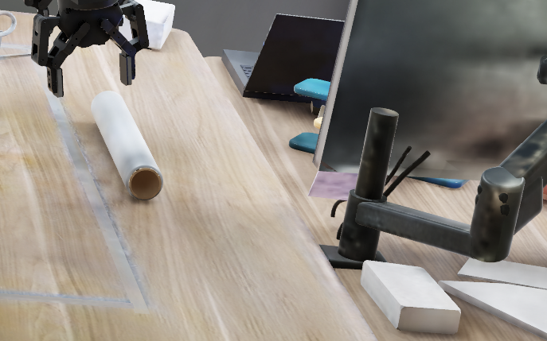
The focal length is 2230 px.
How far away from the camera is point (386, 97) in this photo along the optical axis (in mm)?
2770

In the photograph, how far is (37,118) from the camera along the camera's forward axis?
3013mm

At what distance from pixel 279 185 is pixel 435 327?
1.329 ft

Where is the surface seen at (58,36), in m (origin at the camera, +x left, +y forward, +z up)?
(0.264, 2.733, 0.164)

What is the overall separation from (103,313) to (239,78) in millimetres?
1146

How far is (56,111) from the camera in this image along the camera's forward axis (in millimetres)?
3056

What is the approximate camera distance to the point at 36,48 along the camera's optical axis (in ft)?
8.91

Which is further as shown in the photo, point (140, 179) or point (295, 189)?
point (295, 189)

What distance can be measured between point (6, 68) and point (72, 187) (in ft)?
1.73

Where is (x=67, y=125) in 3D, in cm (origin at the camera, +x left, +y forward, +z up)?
(27.8, 300.3, 6.1)

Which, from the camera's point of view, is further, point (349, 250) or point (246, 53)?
point (246, 53)

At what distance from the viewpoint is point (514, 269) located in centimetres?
282.3

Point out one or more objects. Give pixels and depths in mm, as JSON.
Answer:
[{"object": "plastic wrap roll", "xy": [143, 179], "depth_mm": 2796}, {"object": "white flat box", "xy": [406, 306], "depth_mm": 2549}]

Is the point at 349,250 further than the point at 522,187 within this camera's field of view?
Yes

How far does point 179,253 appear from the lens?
101.60 inches

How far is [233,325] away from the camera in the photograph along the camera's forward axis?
2386 millimetres

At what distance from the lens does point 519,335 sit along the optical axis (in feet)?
8.55

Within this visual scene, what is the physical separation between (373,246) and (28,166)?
1.465 feet
